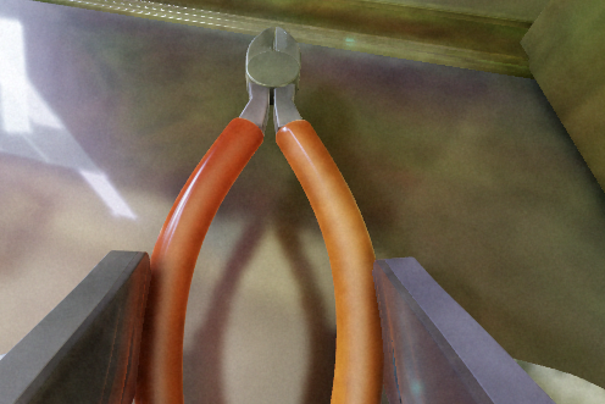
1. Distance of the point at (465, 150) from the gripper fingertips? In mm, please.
108 mm
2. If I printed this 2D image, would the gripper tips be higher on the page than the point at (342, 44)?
no
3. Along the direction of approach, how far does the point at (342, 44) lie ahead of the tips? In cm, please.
11.6 cm
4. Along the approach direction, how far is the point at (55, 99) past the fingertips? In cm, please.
9.2 cm
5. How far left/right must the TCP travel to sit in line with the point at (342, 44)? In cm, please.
4.0 cm right
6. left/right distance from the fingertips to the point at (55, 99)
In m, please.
0.095 m left
